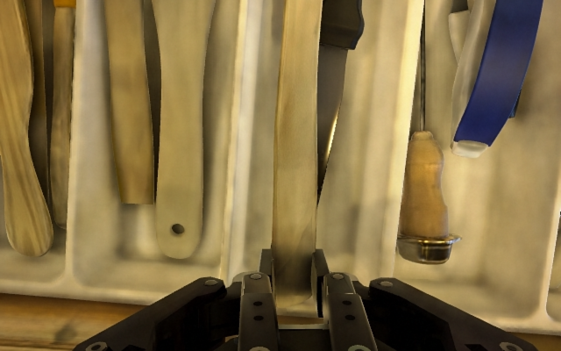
**I'd like the distance from the camera to the wooden handled utensil at [428, 207]. Round it.**
around 0.21 m

**Given the wooden spoon at [175, 19] and the surface at [507, 64], return the one closer to the camera.**
the surface at [507, 64]

**Which sits further from the lens, the light wooden utensil at [299, 130] or the surface at [195, 220]?**
the surface at [195, 220]

**Estimate how far from the lens the wooden spatula at [133, 182] is. Round it.**
around 0.22 m

